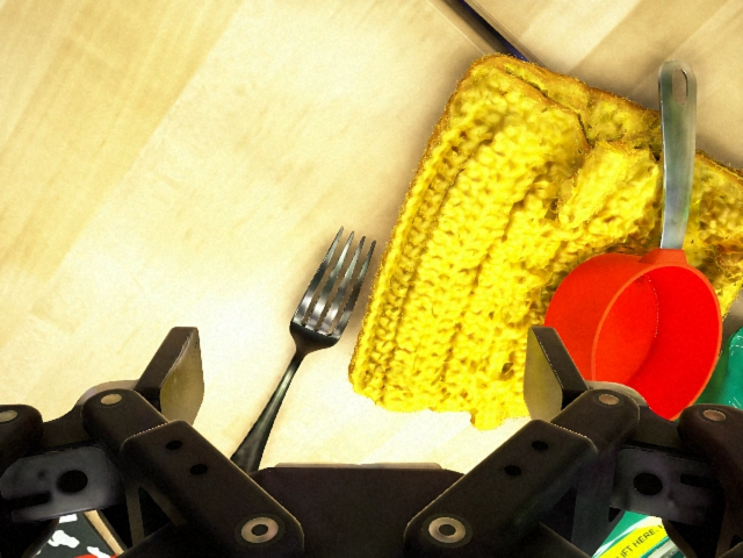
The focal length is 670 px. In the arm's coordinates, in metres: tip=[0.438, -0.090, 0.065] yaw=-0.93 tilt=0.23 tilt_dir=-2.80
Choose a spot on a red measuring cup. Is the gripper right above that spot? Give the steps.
Red measuring cup: at (649, 319)
Where the gripper would land: (387, 155)
Offset right in the image: about 0.126 m
Offset up in the image: about -0.069 m
Image right, in the arm's axes = (cos(yaw), sin(yaw)) = (cos(-0.93), sin(-0.93)) = (0.598, -0.802)
Image up, in the arm's axes = (-sin(yaw), cos(yaw)) = (0.802, 0.598)
Move = offset right * image right + offset up * image up = 0.126 * (0.598, -0.802) + (-0.069) * (0.802, 0.598) = (0.020, -0.142) m
New position = tip + move = (0.438, -0.090) + (0.020, -0.142) = (0.458, -0.232) m
Distance to move = sqrt(0.020^2 + (-0.142)^2) = 0.143 m
Lined up (within 0.02 m)? 0.143 >= 0.02, so no
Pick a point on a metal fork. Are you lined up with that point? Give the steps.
Metal fork: at (314, 337)
Where the gripper would land: (387, 155)
Offset right in the image: about -0.037 m
Offset up in the image: about -0.095 m
Image right, in the arm's axes = (cos(yaw), sin(yaw)) = (cos(-0.93), sin(-0.93)) = (0.598, -0.802)
Image up, in the arm's axes = (-sin(yaw), cos(yaw)) = (0.802, 0.598)
Move = offset right * image right + offset up * image up = -0.037 * (0.598, -0.802) + (-0.095) * (0.802, 0.598) = (-0.098, -0.027) m
New position = tip + move = (0.438, -0.090) + (-0.098, -0.027) = (0.340, -0.117) m
Distance to move = sqrt((-0.098)^2 + (-0.027)^2) = 0.102 m
Lined up (within 0.02 m)? 0.102 >= 0.02, so no
